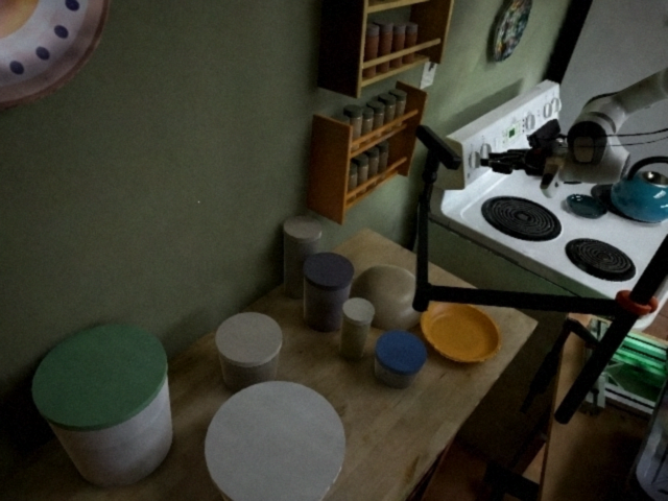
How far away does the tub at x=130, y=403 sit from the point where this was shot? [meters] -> about 0.69 m
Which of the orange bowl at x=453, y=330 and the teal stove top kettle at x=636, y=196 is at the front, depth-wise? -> the orange bowl
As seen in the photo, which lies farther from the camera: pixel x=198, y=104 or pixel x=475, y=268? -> pixel x=475, y=268
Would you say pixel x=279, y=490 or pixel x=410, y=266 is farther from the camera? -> pixel x=410, y=266
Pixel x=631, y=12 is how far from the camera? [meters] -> about 1.77 m
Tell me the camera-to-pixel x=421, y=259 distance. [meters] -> about 1.00 m
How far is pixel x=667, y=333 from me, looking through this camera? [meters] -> about 2.48 m
